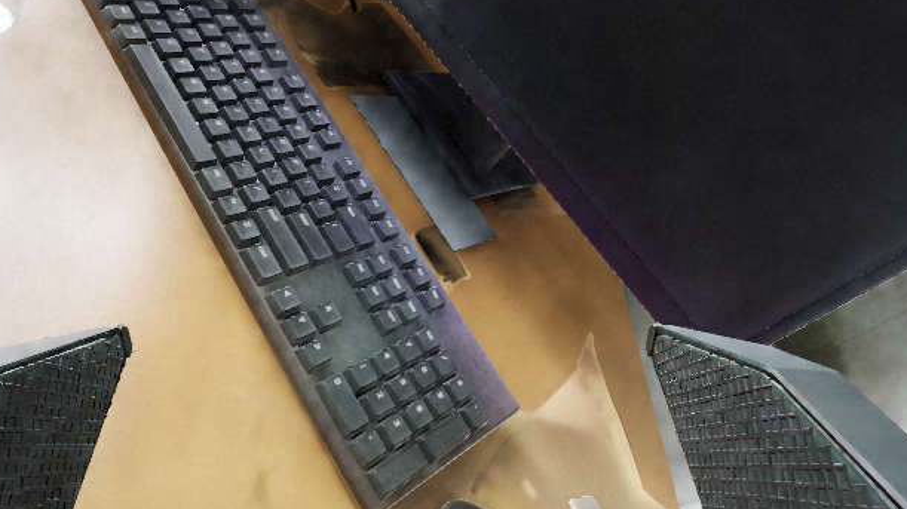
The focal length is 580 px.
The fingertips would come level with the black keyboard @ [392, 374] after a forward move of 21 cm.
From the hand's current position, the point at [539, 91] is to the right.
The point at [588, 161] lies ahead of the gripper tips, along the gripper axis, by 31 cm.
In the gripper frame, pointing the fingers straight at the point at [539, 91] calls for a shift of 10 cm right and 2 cm down.
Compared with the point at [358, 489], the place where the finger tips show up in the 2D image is higher.
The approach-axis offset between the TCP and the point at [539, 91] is 34 cm.
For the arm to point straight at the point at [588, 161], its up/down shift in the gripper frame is 6 cm down.
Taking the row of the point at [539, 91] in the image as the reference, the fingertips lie below it.
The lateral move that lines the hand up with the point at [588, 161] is 13 cm right.
